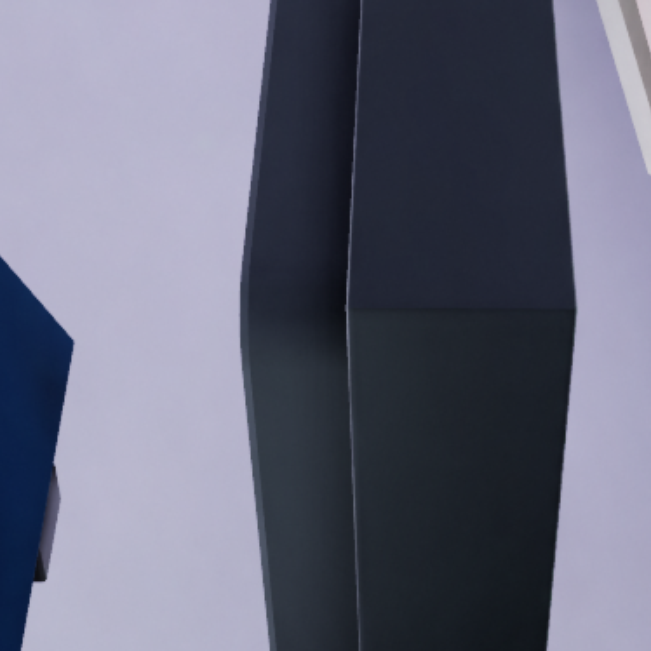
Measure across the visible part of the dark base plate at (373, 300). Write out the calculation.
Real span ≈ 1.4 cm
Edges: (255, 501), (560, 501)
Apparent span = 560 - 255 = 305 px
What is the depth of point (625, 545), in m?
0.789
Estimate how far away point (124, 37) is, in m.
0.757
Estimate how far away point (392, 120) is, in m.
0.081
